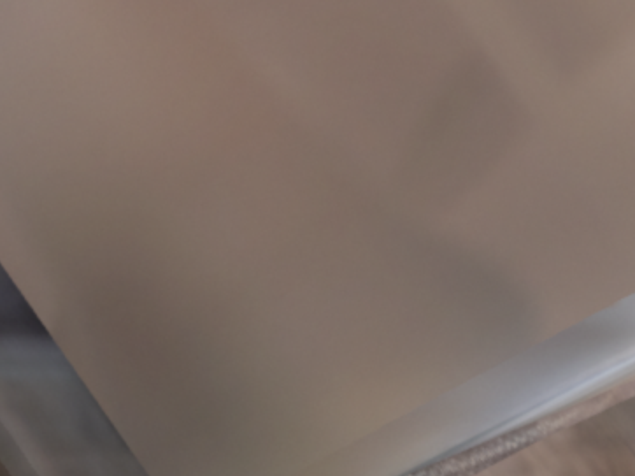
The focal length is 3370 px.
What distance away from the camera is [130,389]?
519 millimetres

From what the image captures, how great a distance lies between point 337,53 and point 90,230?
5.0 cm

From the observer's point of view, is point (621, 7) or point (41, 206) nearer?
point (621, 7)

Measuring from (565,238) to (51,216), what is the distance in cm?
8.3

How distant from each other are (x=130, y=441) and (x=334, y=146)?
0.190ft

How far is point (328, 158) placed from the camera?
0.502 metres

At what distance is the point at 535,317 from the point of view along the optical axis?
0.495 m

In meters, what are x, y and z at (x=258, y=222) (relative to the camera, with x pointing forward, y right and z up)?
(0.508, -0.009, 0.002)

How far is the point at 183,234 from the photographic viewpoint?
1.681ft

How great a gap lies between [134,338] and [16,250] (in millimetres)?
24

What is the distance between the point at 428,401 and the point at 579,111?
5.1 centimetres

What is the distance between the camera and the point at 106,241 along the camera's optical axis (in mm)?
517

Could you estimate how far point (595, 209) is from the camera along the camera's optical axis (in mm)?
488

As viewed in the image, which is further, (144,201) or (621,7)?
(144,201)

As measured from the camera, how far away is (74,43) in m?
0.515

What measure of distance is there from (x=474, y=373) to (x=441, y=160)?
3.2 centimetres

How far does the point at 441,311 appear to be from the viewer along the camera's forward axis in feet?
1.636

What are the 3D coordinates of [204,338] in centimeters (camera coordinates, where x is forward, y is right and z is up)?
(51.3, -1.7, -1.5)

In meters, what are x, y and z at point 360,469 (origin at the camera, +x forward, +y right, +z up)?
(0.515, 0.007, -0.035)

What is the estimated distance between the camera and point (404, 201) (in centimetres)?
49.8
